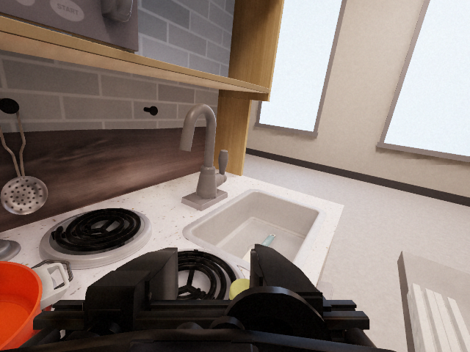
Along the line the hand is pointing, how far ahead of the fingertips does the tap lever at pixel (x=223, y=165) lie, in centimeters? 36.3cm
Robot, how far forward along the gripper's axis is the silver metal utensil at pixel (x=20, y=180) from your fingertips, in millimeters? 182mm
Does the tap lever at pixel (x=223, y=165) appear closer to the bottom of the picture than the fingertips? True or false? false
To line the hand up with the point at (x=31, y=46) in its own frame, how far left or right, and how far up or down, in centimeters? 18.0cm left, then 17.0cm up
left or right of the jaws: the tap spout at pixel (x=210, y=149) left
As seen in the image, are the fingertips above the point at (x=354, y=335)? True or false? true
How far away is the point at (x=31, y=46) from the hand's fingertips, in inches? 10.4in
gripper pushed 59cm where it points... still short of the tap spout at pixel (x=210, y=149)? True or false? false
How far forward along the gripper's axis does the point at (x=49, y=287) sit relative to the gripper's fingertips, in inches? 2.4in
